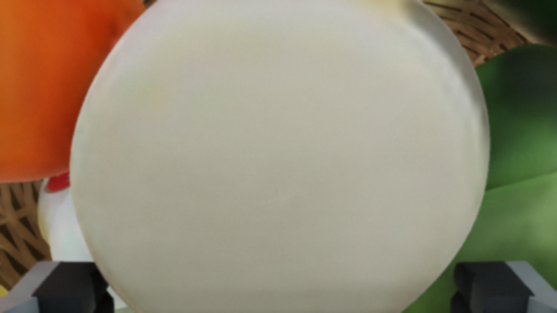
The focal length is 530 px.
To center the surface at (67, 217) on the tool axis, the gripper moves 0.057 m left and 0.008 m up.
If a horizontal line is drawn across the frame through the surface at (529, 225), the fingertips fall below it.
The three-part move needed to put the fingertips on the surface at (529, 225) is 0.057 m right, 0.013 m up and 0.005 m forward.
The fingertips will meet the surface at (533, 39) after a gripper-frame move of 0.073 m right, 0.052 m up and 0.049 m forward.
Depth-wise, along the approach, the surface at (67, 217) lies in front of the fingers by 0.023 m.
